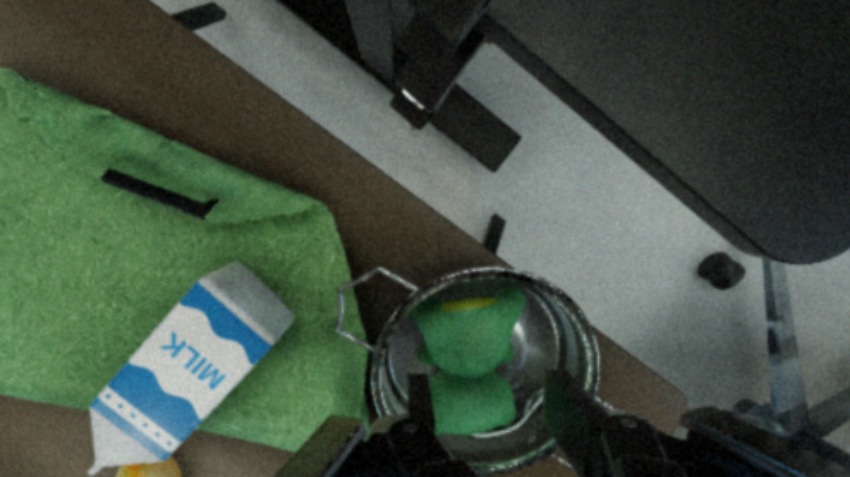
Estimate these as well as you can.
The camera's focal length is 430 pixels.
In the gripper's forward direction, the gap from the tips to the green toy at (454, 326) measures 1.9 centimetres.
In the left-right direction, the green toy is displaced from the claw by 0.9 centimetres left.
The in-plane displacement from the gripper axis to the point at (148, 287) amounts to 14.7 centimetres left and 3.1 centimetres up.
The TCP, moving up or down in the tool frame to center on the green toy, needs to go 1.9 centimetres up.
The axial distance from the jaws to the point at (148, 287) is 3.9 centimetres.
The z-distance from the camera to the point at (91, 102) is 19.0 centimetres.
